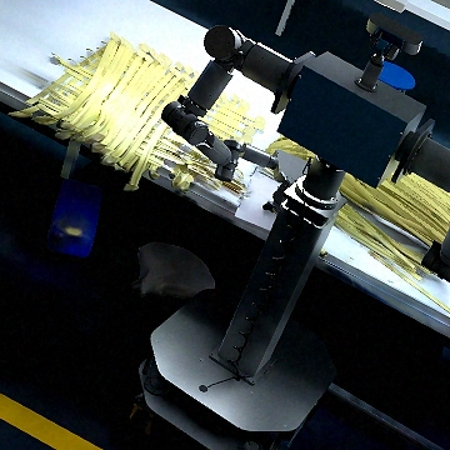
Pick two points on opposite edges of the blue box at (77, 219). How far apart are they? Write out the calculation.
Actual size ~ 17.0 cm
Endpoints: (53, 213), (97, 224)
Size in pixels = sqrt((97 - 53)**2 + (224 - 213)**2) = 45 px
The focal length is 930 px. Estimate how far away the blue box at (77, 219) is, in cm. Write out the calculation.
Distance from the camera = focal length * actual size / size in pixels = 930 * 17.0 / 45 = 351.3 cm
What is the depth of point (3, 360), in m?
3.255
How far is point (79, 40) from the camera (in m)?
3.665
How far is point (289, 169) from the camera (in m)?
3.007
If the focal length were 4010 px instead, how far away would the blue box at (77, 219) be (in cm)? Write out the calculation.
Distance from the camera = focal length * actual size / size in pixels = 4010 * 17.0 / 45 = 1514.9 cm
